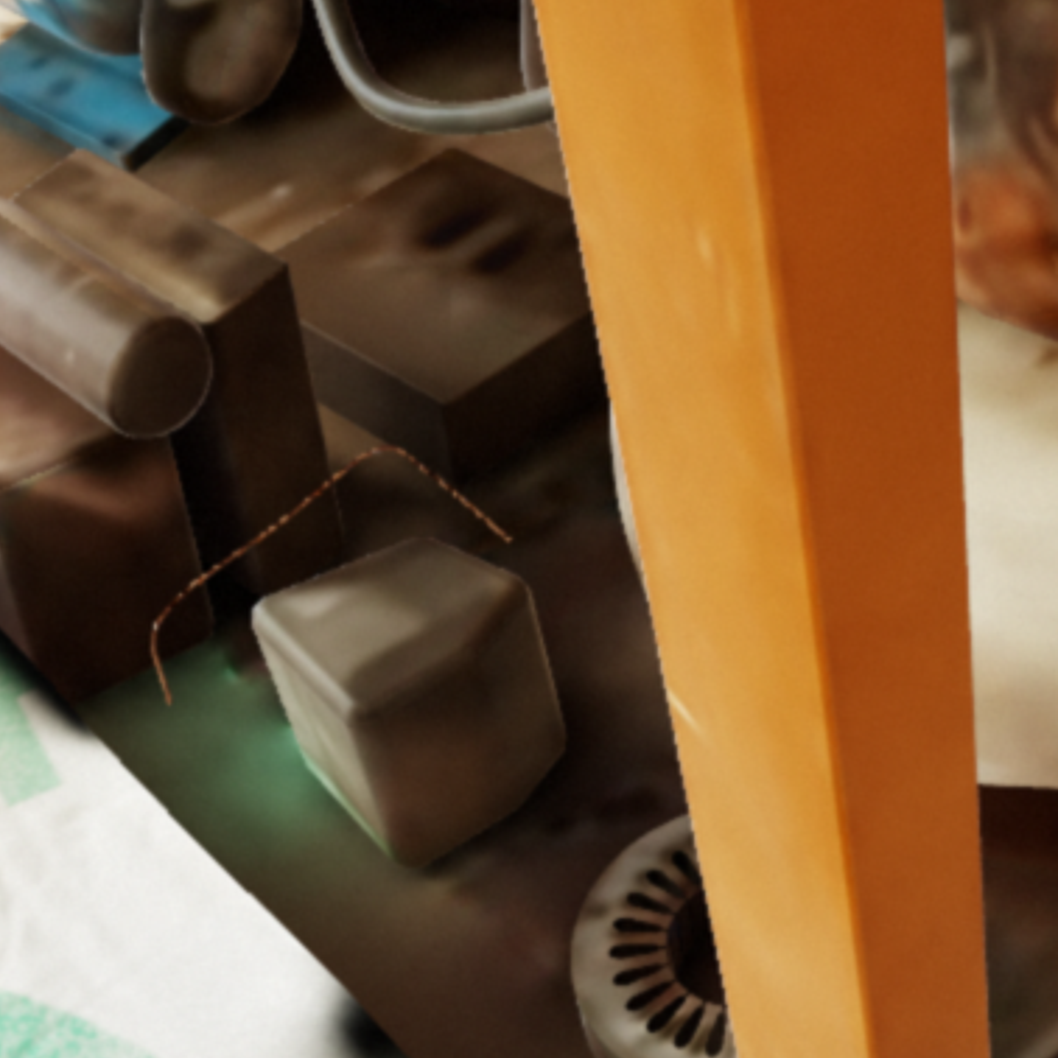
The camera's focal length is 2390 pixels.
i wonder if the grey block is wider than 11 centimetres
Write 1 for yes and 0 for no. 0
